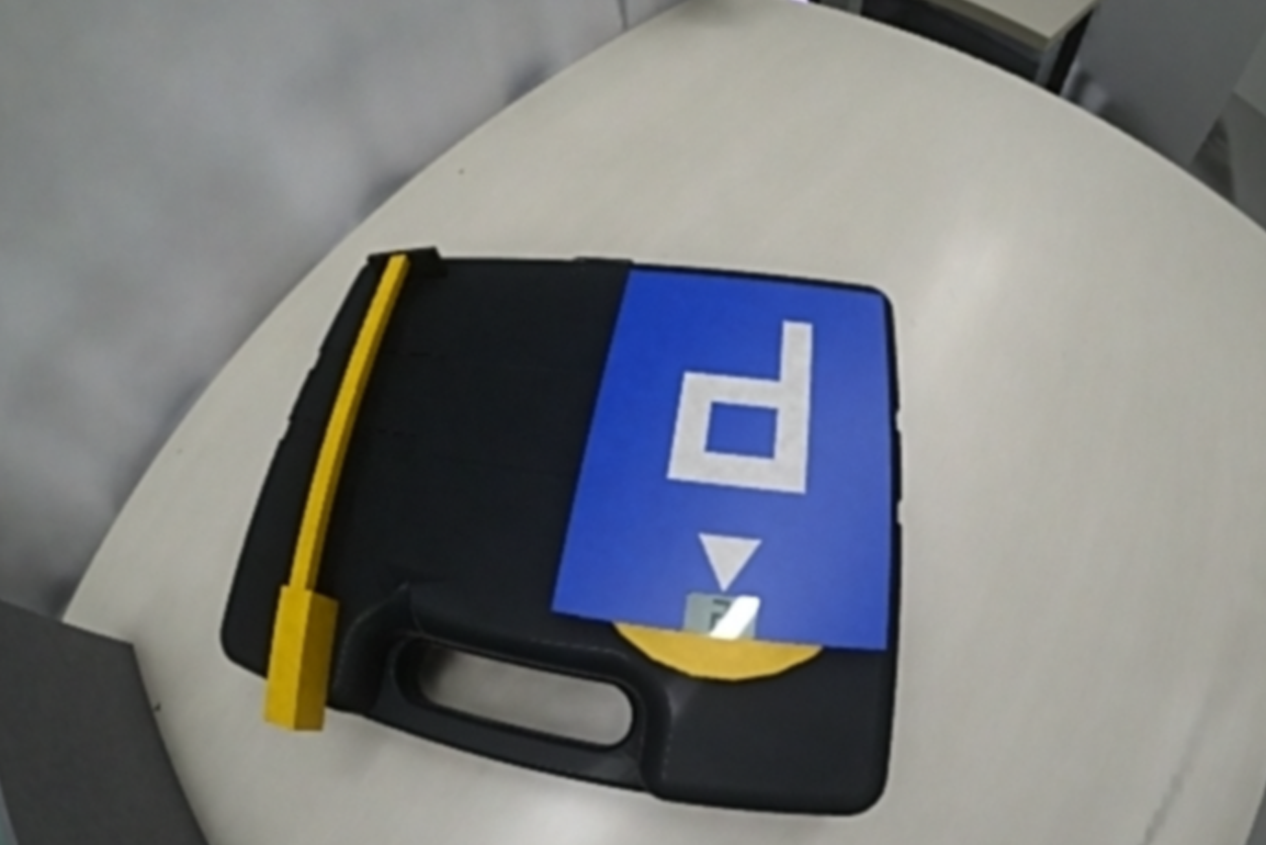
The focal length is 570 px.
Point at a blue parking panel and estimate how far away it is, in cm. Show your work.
Pixel: (788, 486)
Edges: (581, 463), (890, 494)
Apparent size = sqrt((890 - 581)^2 + (494 - 463)^2) = 311 px
Actual size ≈ 10.6 cm
Distance from the camera = focal length * actual size / apparent size = 570 * 10.6 / 311 = 19.4 cm
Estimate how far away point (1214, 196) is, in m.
0.373
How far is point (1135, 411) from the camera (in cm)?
26.8
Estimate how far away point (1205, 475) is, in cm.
24.7
